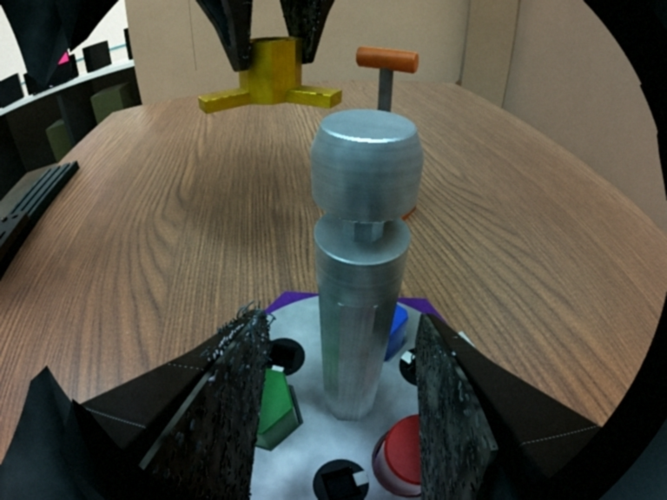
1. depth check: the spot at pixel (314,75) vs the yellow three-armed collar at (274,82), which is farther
spot at pixel (314,75)
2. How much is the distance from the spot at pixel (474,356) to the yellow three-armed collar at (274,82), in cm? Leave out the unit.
17.0
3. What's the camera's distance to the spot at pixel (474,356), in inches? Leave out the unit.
2.6
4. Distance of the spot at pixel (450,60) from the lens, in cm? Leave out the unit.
65.9
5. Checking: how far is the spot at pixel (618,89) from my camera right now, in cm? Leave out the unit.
29.4
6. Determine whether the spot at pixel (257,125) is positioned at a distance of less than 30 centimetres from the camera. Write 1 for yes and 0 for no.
0
